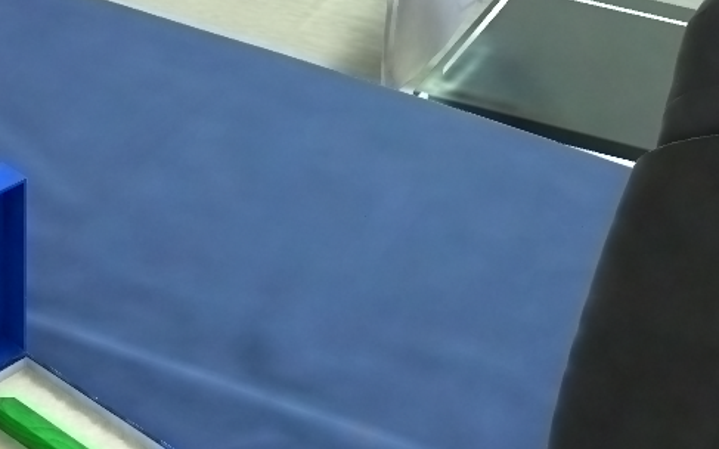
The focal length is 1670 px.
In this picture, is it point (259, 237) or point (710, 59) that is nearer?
point (710, 59)

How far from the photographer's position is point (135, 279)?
2.831 feet

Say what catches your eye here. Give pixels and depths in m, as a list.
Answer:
- green bar (21, 424): 0.737 m

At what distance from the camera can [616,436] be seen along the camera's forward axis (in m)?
0.445

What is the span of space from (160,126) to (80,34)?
0.126m

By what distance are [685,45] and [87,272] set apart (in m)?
0.439

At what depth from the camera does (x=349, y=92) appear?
3.449 ft

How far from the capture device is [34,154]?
957 millimetres

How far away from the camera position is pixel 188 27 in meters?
1.105

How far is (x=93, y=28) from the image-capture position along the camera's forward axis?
1092 mm

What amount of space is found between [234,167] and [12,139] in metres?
0.132

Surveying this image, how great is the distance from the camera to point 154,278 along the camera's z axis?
2.839 feet

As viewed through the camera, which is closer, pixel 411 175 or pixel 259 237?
pixel 259 237

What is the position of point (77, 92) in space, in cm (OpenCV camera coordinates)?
(-17.4, -8.2, 102.1)

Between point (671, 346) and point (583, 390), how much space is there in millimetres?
31

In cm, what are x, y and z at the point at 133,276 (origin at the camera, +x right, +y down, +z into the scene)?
(-11.8, 2.7, 86.5)

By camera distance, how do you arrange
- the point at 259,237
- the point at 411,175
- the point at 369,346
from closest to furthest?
the point at 369,346
the point at 259,237
the point at 411,175

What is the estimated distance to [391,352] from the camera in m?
0.835
